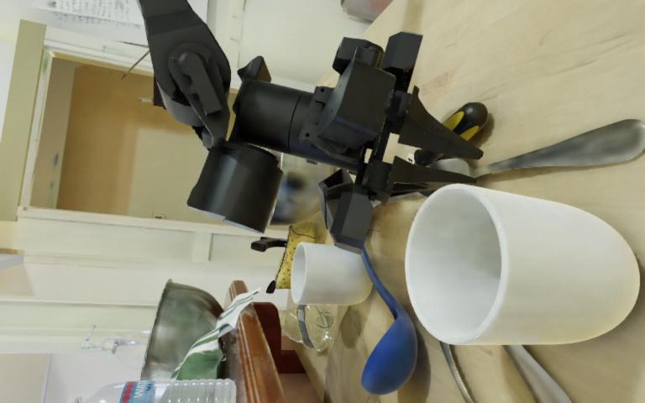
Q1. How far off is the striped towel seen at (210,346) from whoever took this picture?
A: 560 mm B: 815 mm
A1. A

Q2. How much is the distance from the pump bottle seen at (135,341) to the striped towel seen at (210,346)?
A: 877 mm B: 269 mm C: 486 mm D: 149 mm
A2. B

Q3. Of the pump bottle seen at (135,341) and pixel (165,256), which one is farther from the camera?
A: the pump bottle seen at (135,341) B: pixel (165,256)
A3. B

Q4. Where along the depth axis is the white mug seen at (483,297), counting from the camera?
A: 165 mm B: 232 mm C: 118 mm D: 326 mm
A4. B

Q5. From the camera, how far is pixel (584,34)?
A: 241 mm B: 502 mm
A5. A

